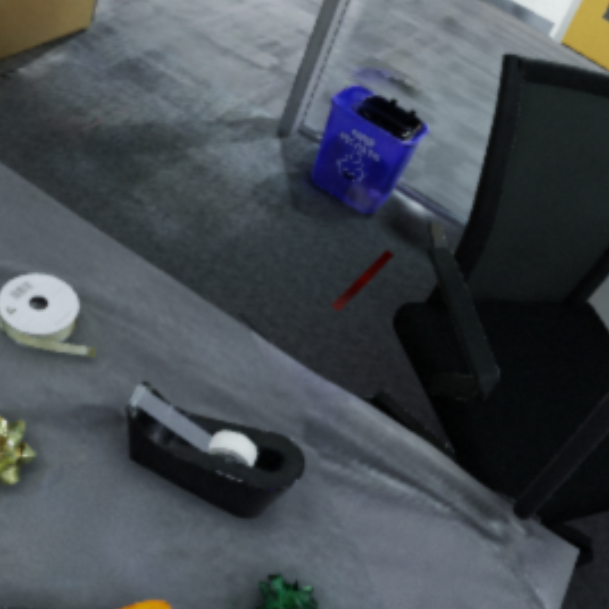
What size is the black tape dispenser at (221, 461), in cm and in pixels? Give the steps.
Real size ≈ 14.7 cm
Edges: (127, 424), (290, 488)
Size in pixels = sqrt((290 - 127)^2 + (488 - 424)^2) = 175 px
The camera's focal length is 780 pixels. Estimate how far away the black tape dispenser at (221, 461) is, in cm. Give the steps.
Distance from the camera = focal length * real size / size in pixels = 780 * 14.7 / 175 = 65.5 cm
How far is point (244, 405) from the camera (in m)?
0.763
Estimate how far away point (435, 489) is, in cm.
75.3
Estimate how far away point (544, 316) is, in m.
1.493
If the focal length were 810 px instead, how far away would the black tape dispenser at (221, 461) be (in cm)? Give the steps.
Distance from the camera = focal length * real size / size in pixels = 810 * 14.7 / 175 = 68.0 cm
